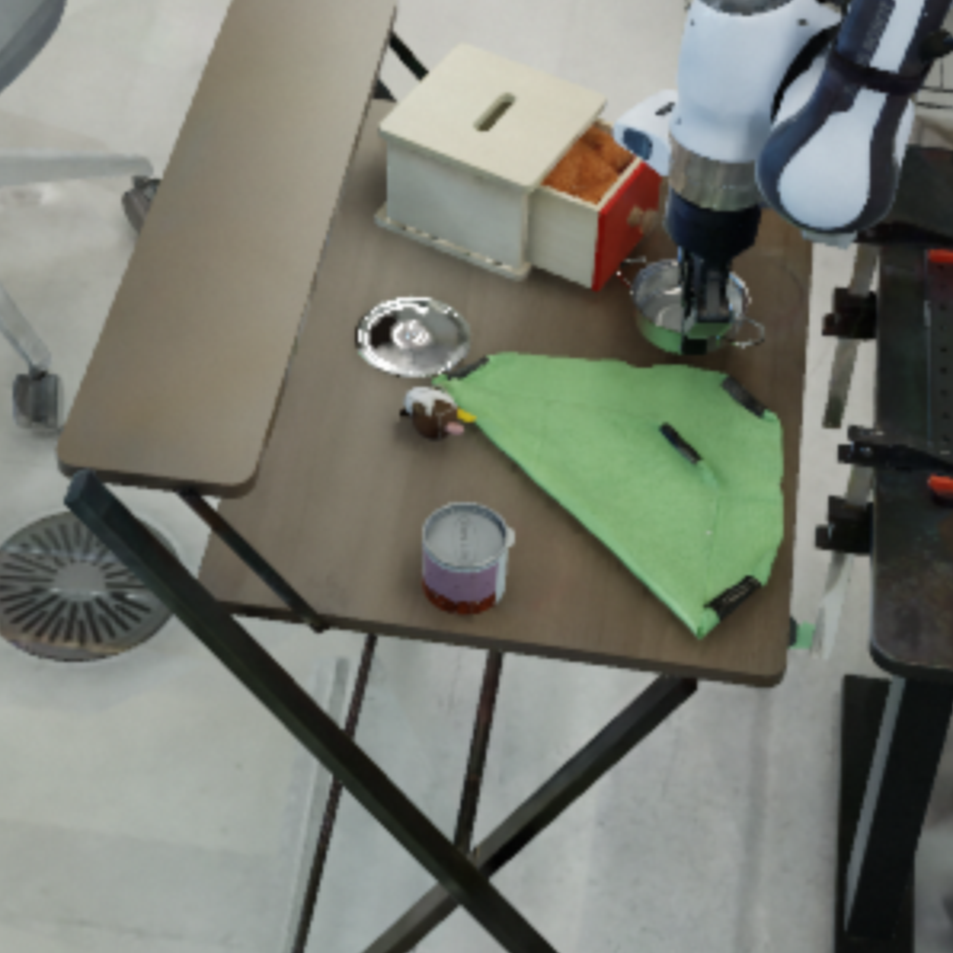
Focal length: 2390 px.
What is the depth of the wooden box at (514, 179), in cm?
211.7
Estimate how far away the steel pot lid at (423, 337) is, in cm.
199.5
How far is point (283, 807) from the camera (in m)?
2.50
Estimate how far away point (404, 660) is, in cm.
265.9
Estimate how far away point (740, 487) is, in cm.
189.1
